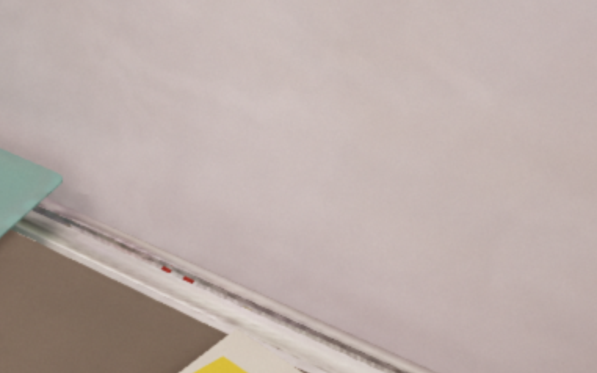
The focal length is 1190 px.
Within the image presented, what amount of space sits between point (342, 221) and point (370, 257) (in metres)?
0.03

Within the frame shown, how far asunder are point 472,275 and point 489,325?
39 mm

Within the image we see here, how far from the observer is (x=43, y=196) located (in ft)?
2.94

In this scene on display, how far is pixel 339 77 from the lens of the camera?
28.66 inches

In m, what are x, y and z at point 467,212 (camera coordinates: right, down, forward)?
(0.102, 0.016, 0.728)

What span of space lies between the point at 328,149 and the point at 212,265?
180 millimetres

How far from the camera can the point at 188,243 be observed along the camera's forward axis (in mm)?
903

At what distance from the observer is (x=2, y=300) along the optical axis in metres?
0.81

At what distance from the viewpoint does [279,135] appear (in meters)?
0.78

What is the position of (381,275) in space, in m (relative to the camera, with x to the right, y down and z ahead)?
(0.055, 0.059, 0.801)

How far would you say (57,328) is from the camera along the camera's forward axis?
2.593ft

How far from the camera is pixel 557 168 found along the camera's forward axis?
674 millimetres

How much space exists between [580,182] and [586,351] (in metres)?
0.12

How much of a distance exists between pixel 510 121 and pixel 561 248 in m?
0.09

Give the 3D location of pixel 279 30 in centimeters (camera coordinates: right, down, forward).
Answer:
(-1.2, -9.6, 73.5)

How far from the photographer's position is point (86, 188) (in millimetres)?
941

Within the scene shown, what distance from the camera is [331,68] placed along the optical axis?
727 mm
